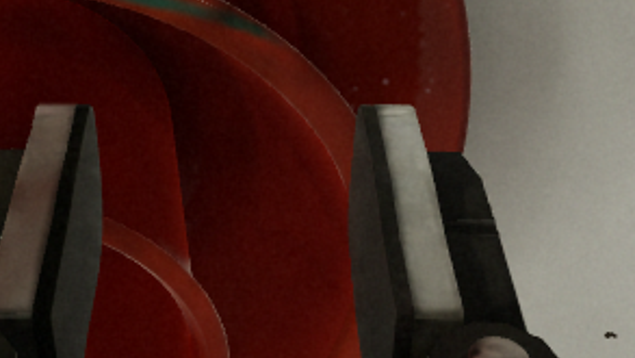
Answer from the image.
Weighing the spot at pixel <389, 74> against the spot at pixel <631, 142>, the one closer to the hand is the spot at pixel <389, 74>.
